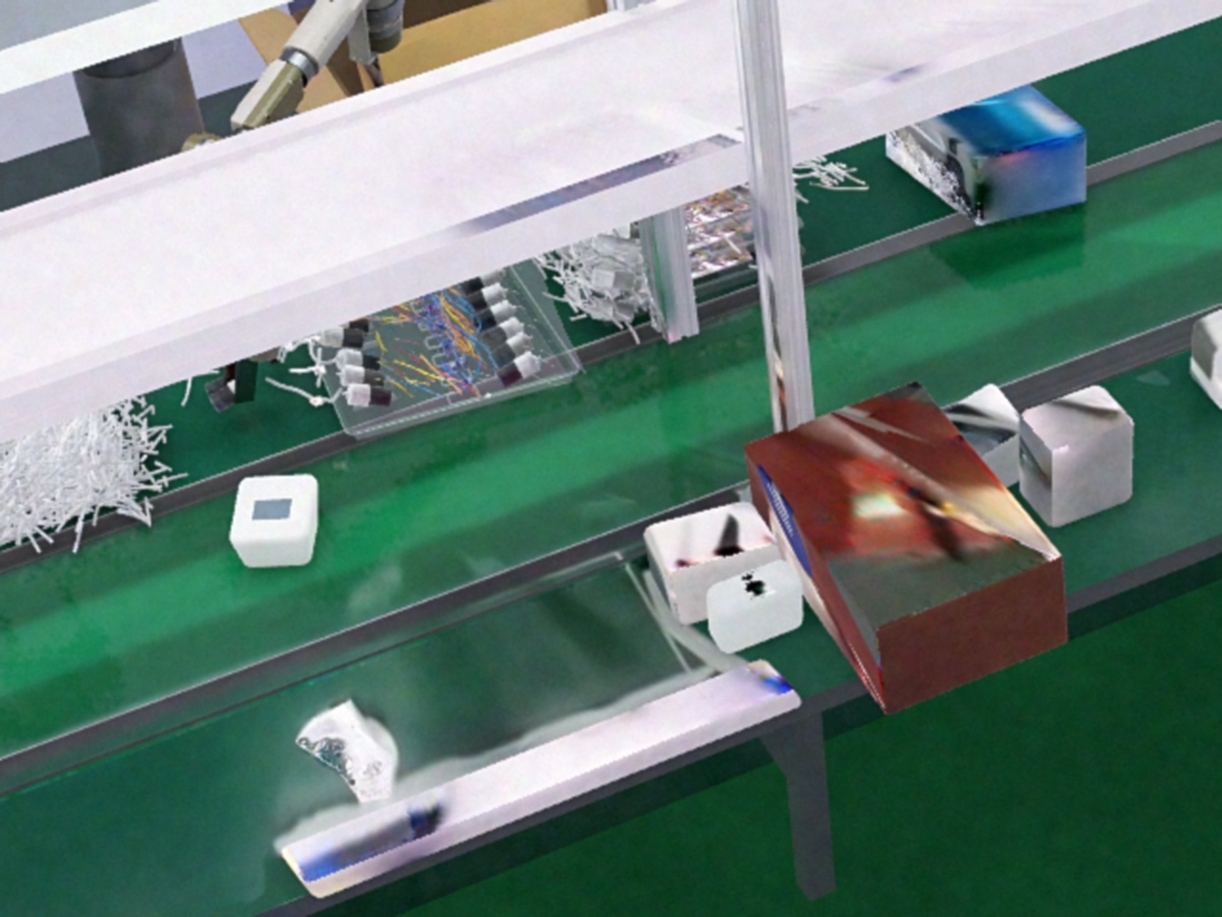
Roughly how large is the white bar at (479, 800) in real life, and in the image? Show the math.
Physical size ~ 56.1 cm
Edges: (296, 874), (784, 679)
Apparent size = sqrt((784 - 296)**2 + (874 - 679)**2) = 526 px
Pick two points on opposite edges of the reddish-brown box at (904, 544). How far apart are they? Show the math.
Physical size ~ 25.2 cm
Edges: (808, 602), (1002, 485)
Apparent size = sqrt((1002 - 808)**2 + (602 - 485)**2) = 227 px
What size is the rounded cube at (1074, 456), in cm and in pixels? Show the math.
Physical size ~ 14.1 cm
Edges: (1019, 476), (1132, 436)
Apparent size = sqrt((1132 - 1019)**2 + (476 - 436)**2) = 120 px
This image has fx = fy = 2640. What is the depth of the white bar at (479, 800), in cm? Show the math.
Depth = focal length * physical size / apparent size = 2640 * 56.1 / 526 = 281.6 cm
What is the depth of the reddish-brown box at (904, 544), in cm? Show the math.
Depth = focal length * physical size / apparent size = 2640 * 25.2 / 227 = 293.1 cm
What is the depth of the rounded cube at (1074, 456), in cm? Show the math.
Depth = focal length * physical size / apparent size = 2640 * 14.1 / 120 = 310.2 cm
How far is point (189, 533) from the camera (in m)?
3.191
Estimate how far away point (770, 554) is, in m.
2.950
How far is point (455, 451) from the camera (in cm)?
325.0
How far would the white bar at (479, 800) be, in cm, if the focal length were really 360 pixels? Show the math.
Depth = focal length * physical size / apparent size = 360 * 56.1 / 526 = 38.4 cm
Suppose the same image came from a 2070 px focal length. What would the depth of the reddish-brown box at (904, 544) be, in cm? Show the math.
Depth = focal length * physical size / apparent size = 2070 * 25.2 / 227 = 229.8 cm
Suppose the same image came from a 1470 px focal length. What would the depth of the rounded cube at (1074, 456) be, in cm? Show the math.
Depth = focal length * physical size / apparent size = 1470 * 14.1 / 120 = 172.7 cm
